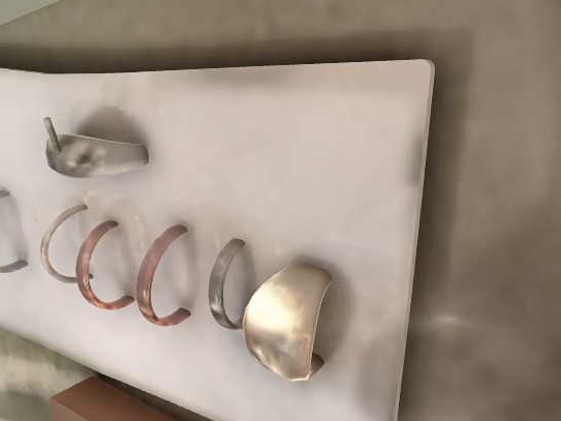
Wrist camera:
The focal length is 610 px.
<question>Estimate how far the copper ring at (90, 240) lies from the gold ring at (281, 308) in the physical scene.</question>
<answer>5 centimeters</answer>
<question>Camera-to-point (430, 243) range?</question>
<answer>11 centimeters</answer>
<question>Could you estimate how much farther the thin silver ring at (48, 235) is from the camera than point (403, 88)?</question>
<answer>4 centimeters</answer>
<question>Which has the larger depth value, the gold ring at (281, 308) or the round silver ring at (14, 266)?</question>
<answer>The round silver ring</answer>
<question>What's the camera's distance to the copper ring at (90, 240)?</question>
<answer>13 centimeters</answer>
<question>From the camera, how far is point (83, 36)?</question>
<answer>14 centimeters</answer>
